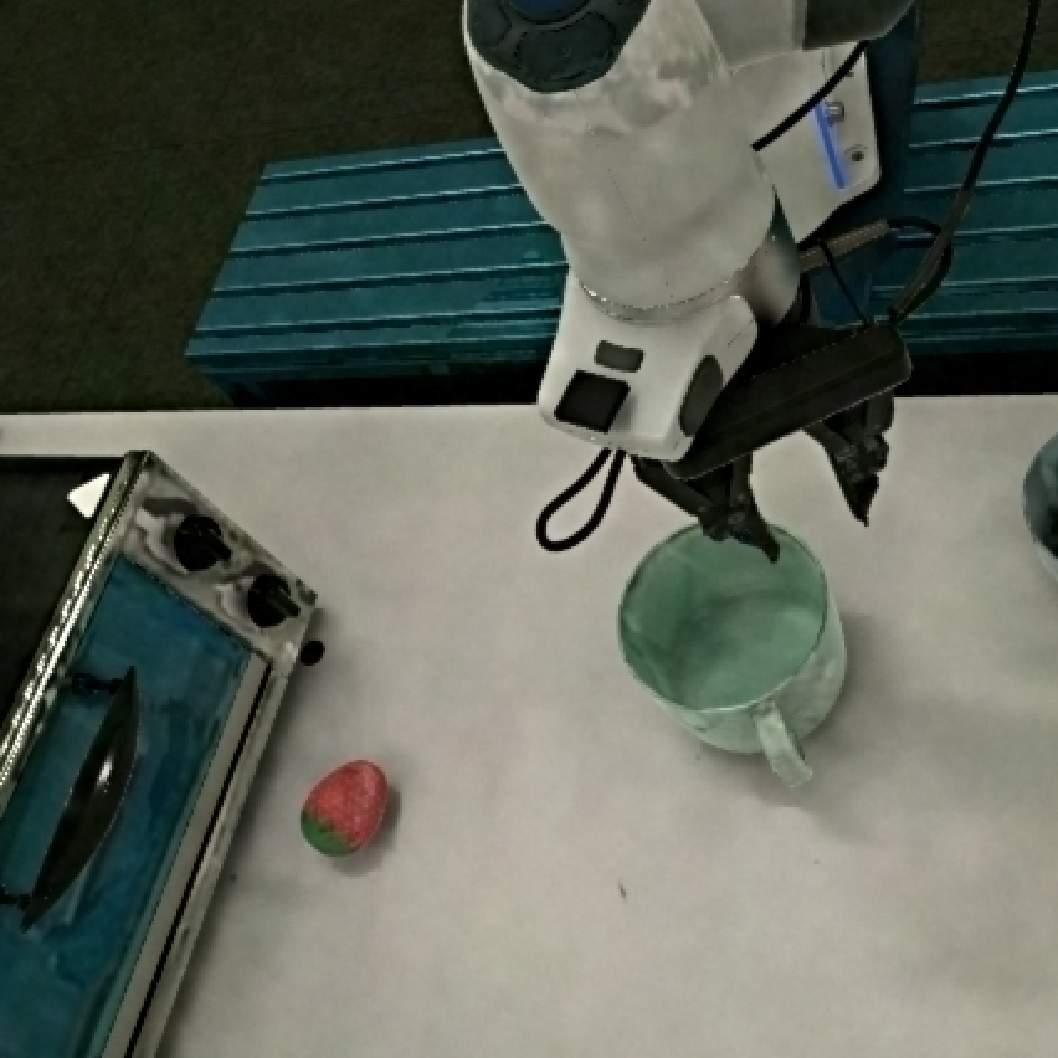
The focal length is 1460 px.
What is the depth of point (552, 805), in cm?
89.4
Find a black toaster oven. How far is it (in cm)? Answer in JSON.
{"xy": [100, 614], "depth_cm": 86.6}
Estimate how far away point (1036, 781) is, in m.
0.794
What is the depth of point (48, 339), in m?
2.355
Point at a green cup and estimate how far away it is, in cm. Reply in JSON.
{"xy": [714, 661], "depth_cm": 90.6}
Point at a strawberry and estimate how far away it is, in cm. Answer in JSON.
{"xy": [324, 818], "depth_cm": 90.2}
